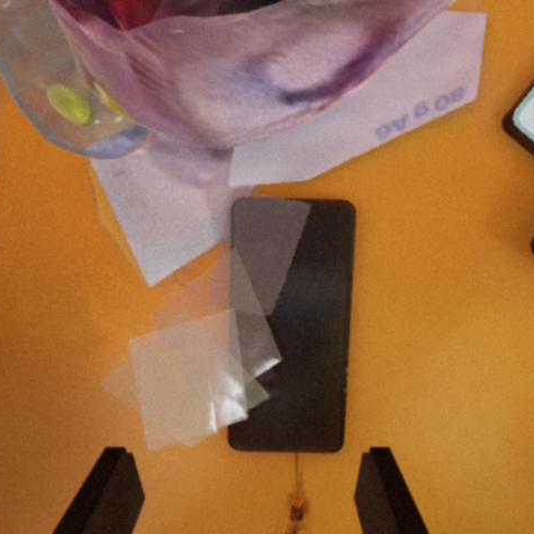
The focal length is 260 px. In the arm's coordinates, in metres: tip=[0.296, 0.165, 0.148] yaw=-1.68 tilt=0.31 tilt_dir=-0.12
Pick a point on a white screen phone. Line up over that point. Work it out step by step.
White screen phone: at (526, 122)
Where the gripper would land: (257, 376)
Error right in the picture ≈ 0.166 m
Error up in the picture ≈ 0.159 m
Picture right, in the arm's axes = (cos(yaw), sin(yaw)) = (cos(-1.68), sin(-1.68)) = (-0.109, -0.994)
Picture up, in the arm's axes = (-sin(yaw), cos(yaw)) = (0.994, -0.109)
Move = error right * picture right + error up * picture up = 0.166 * (-0.109, -0.994) + 0.159 * (0.994, -0.109) = (0.140, -0.182) m
Goal = tip + move = (0.296, 0.165) + (0.140, -0.182) = (0.436, -0.017) m
Distance to move = sqrt(0.140^2 + (-0.182)^2) = 0.230 m
Already lined up (within 0.02 m)? 0.230 >= 0.02, so no
